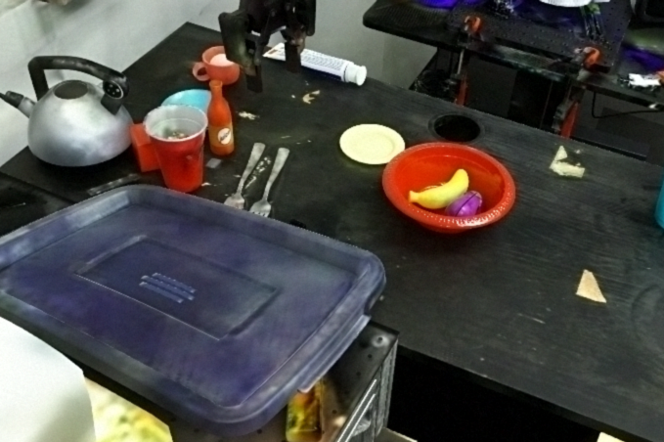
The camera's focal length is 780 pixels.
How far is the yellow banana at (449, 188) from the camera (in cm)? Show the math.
Actual span ≈ 7.8 cm
Opposite edges: (417, 203), (468, 181)
Span in the image = √((468 − 417)² + (203 − 181)²) = 56 px
Depth = focal length × actual span / span in the image = 780 × 7.8 / 56 = 108.6 cm
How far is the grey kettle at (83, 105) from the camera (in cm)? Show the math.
Actual span ≈ 16.3 cm
Opposite edges: (27, 141), (127, 78)
Span in the image = √((127 − 27)² + (141 − 78)²) = 118 px
Depth = focal length × actual span / span in the image = 780 × 16.3 / 118 = 107.7 cm
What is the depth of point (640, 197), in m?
1.131
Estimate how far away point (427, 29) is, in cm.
138.5
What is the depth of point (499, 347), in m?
0.913
